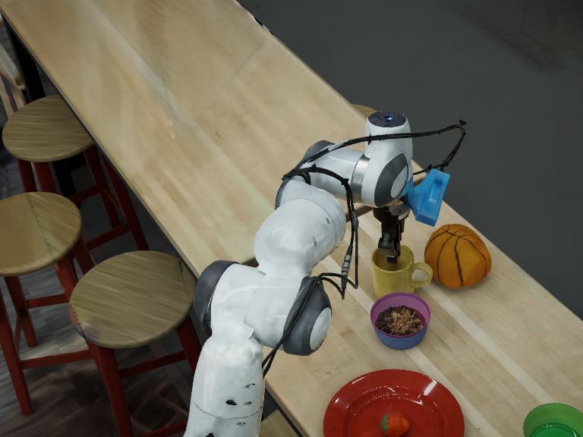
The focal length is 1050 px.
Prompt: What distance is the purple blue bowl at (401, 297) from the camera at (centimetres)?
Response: That's 214 centimeters.

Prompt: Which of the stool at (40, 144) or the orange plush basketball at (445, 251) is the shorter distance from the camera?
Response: The nearer one is the orange plush basketball.

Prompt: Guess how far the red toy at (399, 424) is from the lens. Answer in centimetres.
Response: About 191 centimeters.

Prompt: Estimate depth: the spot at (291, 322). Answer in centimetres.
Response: The camera is 153 centimeters from the spot at (291, 322).

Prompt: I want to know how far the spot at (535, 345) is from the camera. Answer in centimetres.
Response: Maybe 207 centimeters.

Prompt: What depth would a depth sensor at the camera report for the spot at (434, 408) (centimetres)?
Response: About 197 centimeters.

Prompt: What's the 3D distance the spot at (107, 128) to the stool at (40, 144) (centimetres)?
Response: Around 59 centimeters.

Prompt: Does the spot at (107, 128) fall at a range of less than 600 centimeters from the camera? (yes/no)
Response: yes

